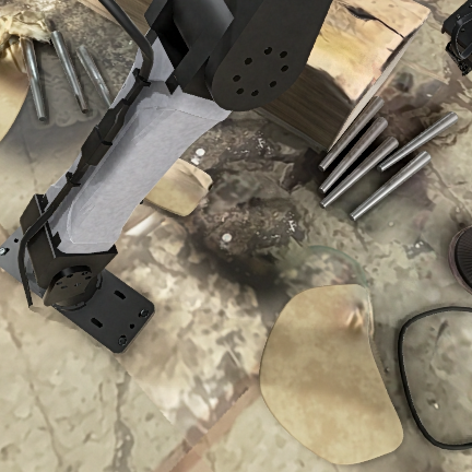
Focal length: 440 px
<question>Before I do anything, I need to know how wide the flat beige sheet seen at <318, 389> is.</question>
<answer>14.0 cm</answer>
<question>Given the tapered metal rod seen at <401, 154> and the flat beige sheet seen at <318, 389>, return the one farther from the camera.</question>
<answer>The tapered metal rod</answer>
